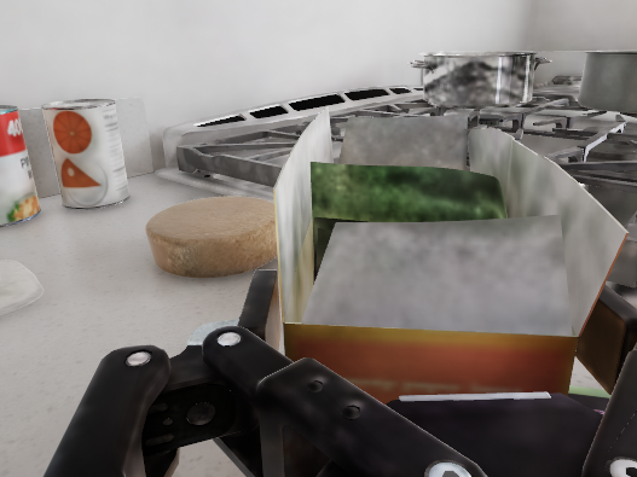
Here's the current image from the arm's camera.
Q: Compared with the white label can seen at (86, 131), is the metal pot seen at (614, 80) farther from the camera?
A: yes
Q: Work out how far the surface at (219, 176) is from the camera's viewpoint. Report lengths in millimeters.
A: The surface at (219, 176) sits about 668 millimeters away.
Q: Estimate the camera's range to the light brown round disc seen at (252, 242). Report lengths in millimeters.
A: 377 millimeters from the camera.
